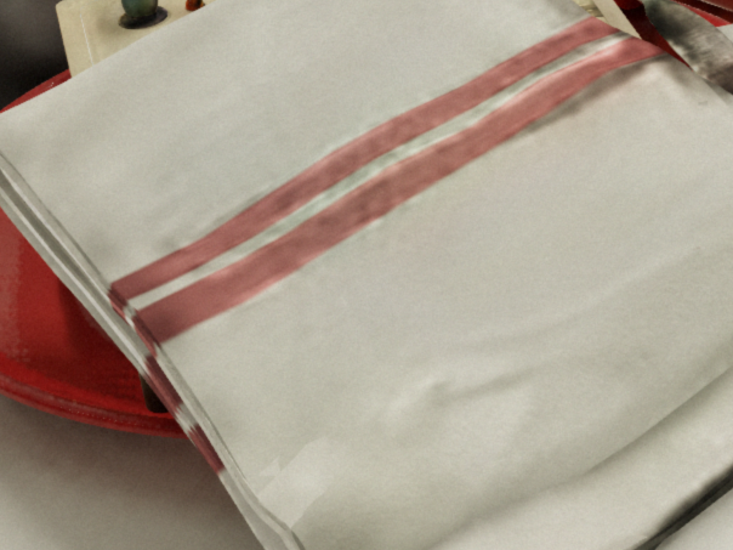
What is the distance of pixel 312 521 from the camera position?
532 millimetres

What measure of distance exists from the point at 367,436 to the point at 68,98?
145 mm

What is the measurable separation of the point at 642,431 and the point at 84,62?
22.6 cm

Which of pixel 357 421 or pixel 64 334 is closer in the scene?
pixel 357 421

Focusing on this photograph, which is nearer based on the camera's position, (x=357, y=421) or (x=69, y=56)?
(x=357, y=421)

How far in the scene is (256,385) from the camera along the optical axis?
22.06 inches

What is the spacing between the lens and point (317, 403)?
554mm

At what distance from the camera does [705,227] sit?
0.59 m

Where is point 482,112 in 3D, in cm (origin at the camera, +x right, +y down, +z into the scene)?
(2.7, -3.8, 61.1)

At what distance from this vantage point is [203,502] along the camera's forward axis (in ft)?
2.02

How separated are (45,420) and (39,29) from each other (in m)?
0.18

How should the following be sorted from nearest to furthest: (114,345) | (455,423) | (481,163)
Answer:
(455,423) → (481,163) → (114,345)

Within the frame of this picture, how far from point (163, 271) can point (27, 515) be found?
0.08 m

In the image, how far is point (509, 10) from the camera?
63.9 centimetres

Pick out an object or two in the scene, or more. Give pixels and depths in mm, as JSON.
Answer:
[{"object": "white towel", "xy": [414, 315], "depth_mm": 568}]

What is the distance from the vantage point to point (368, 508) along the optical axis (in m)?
0.53

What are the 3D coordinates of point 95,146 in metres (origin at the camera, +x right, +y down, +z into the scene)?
(-0.066, -0.031, 0.622)

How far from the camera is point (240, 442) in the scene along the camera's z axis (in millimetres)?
552
